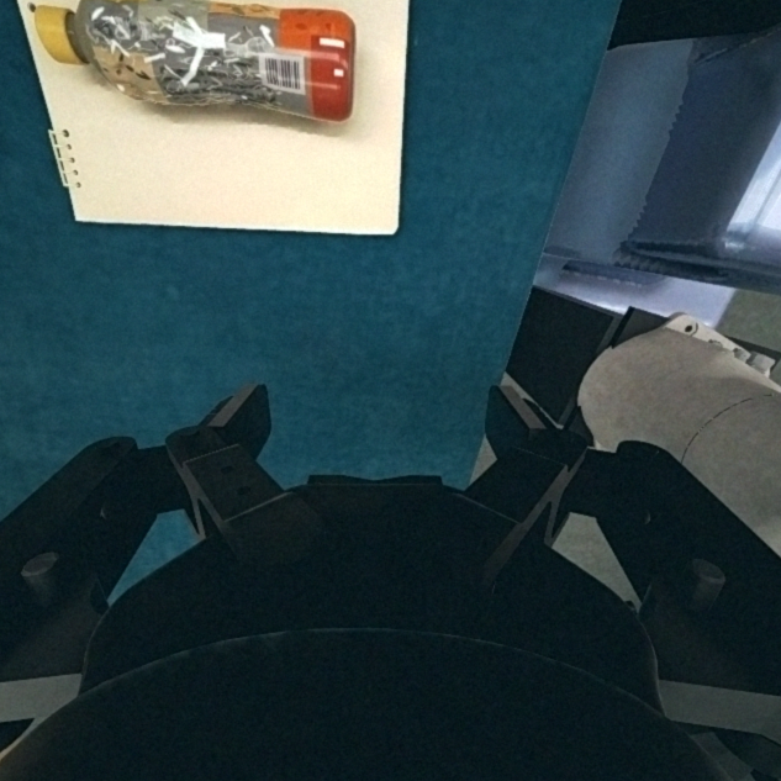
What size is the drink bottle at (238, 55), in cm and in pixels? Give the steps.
True span ≈ 19.8 cm
Endpoints: (66, 29), (355, 73)
Span in pixels = √((355 - 66)² + (73 - 29)²) = 292 px
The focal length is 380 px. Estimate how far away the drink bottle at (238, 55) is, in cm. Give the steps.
Distance = focal length × true span / span in pixels = 380 × 19.8 / 292 = 25.8 cm
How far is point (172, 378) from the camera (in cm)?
41.9
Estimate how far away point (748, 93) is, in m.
0.354
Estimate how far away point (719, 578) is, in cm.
6.0
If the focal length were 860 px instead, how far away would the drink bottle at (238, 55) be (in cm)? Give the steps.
Distance = focal length × true span / span in pixels = 860 × 19.8 / 292 = 58.3 cm
